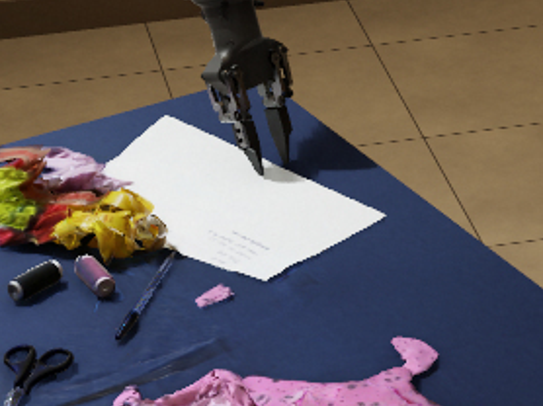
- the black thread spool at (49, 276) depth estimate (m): 2.24
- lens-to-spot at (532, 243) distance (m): 3.83
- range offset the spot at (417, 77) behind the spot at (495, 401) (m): 2.34
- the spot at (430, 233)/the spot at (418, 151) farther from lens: spot at (418, 151)
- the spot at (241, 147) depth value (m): 2.42
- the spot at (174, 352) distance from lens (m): 2.14
